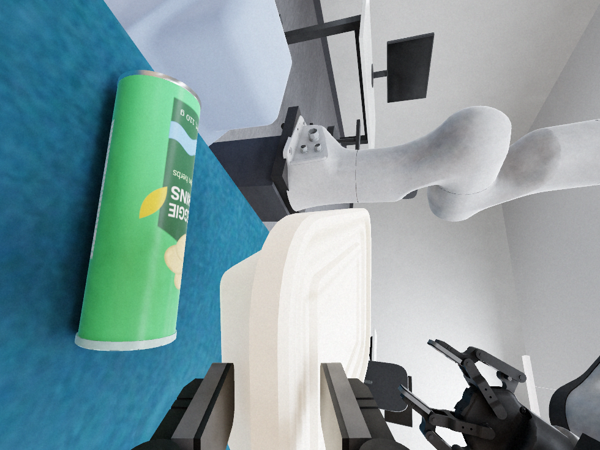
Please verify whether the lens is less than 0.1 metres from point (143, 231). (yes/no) No.
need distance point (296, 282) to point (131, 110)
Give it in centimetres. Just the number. 20.9
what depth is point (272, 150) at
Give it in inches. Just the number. 24.9
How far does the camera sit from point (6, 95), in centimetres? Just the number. 17.2
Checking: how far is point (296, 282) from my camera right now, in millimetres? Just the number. 77
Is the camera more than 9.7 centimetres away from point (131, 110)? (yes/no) Yes.
